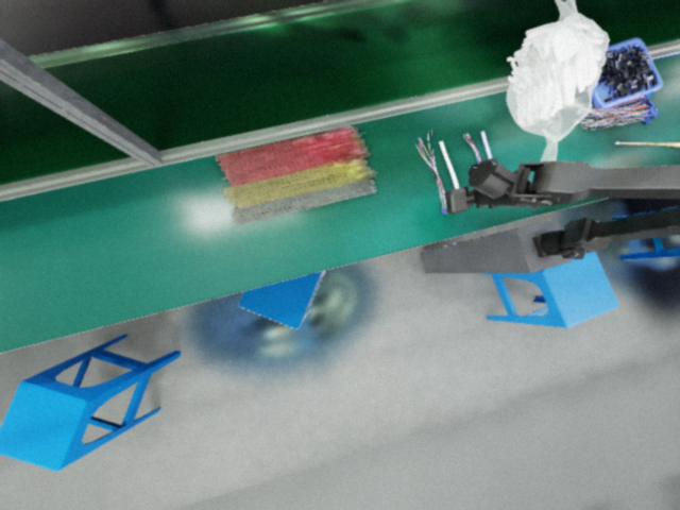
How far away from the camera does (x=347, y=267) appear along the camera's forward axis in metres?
1.393

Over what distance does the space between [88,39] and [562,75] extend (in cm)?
146.3

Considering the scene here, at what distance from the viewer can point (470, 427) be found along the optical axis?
4.392 feet

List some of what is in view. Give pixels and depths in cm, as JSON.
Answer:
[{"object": "aluminium edge rail", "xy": [31, 187], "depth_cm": 63.3}]

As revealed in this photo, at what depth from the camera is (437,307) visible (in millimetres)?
1393

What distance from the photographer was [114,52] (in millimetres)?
683

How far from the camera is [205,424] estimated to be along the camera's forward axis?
1285 mm

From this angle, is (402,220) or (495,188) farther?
(402,220)

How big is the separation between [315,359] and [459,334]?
36.11 inches

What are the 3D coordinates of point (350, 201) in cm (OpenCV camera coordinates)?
(3.1, -16.2, 66.4)

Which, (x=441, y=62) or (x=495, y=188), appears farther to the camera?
(x=441, y=62)

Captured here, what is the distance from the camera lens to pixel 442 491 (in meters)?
1.303

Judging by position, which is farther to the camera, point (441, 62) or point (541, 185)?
point (441, 62)

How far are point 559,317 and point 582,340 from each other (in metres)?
0.793

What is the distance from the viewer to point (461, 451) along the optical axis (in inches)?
52.19

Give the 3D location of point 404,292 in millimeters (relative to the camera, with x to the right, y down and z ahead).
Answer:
(408, 239, 1393)

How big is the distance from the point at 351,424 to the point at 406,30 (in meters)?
1.863

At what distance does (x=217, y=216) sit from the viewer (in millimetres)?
645
